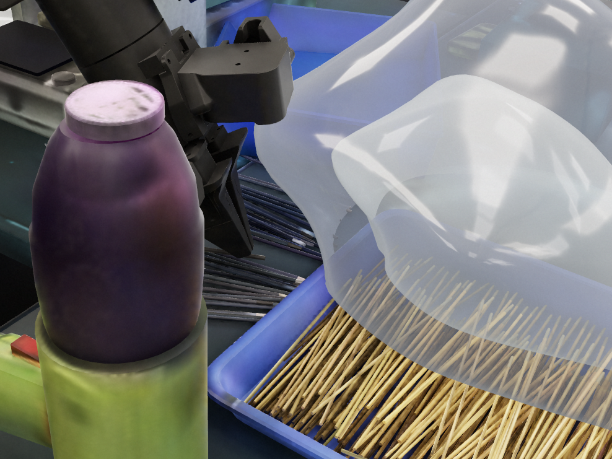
(1) For this image, determine the depth of pixel column 108, row 108. Tell me briefly.
Solution: 25.8 cm from the camera.
(2) Is the heat gun @ column 83, row 365 less than 60 cm out from the lens? Reply YES or NO.
Solution: YES
(3) Check whether pixel column 62, row 414 lies at a greater depth than pixel column 293, row 404. Reply YES or NO.
Solution: NO
(4) Q: distance between pixel column 108, row 108 and the heat gun @ column 83, row 365? Tell me briefly.
Solution: It comes to 9.3 cm.
